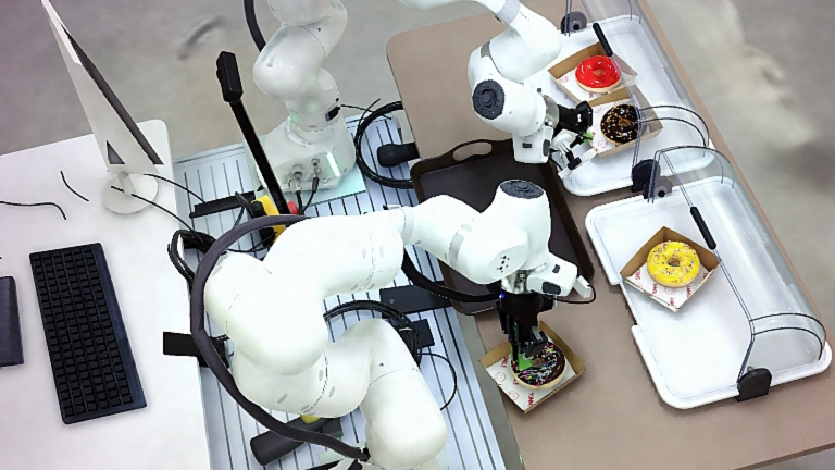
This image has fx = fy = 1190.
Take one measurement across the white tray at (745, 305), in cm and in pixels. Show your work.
Physical size: about 47.7 cm
Edge pixels: (653, 160), (757, 396)
Apparent size = sqrt((757 - 653)^2 + (396 - 160)^2) = 258 px
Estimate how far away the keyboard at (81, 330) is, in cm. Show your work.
Physical size: about 15.5 cm
Edge pixels: (45, 339), (123, 322)
Apparent size = sqrt((123 - 45)^2 + (339 - 322)^2) = 80 px
Depth = focal length * physical size / apparent size = 1190 * 15.5 / 80 = 230.6 cm
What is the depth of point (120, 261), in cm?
246.4
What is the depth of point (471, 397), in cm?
224.6
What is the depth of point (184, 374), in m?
2.280
